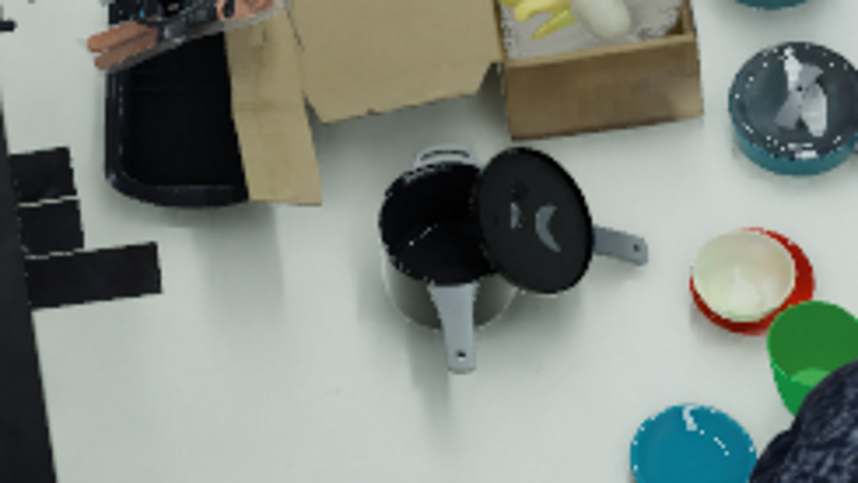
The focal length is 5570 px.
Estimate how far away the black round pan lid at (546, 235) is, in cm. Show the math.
Actual size ≈ 12.1 cm
Edge pixels: (479, 174), (587, 272)
Size in the image = √((587 - 479)² + (272 - 174)²) = 146 px
Depth = focal length × actual size / size in the image = 5570 × 12.1 / 146 = 461.6 cm
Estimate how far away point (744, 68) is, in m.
4.522
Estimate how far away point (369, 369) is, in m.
4.410
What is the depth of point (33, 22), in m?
4.623
